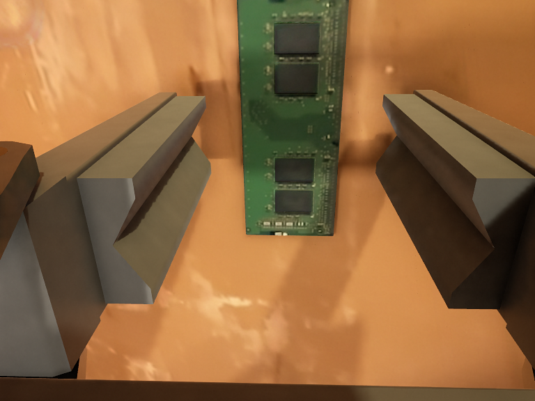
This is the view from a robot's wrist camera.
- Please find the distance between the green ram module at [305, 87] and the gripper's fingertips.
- 1.5 cm
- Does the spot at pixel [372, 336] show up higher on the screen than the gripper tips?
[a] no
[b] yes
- [a] no
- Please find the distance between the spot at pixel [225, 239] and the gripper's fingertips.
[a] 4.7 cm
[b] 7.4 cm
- [a] 4.7 cm
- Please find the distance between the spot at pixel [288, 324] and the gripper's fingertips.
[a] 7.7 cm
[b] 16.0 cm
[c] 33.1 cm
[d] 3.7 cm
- [a] 7.7 cm
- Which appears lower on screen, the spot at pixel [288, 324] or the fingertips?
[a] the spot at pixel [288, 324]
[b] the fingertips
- [a] the spot at pixel [288, 324]
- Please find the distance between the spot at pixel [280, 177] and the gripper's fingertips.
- 1.9 cm
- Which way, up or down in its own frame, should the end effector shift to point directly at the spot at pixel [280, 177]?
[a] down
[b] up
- [a] down
